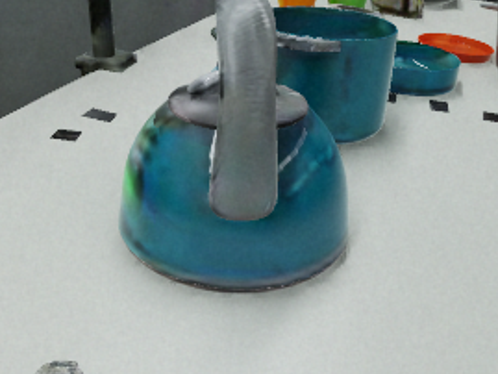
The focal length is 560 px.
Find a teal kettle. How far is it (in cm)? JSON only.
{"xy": [247, 176], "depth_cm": 22.8}
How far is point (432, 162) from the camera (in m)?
0.38
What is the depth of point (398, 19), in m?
0.81
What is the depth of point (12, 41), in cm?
83.8
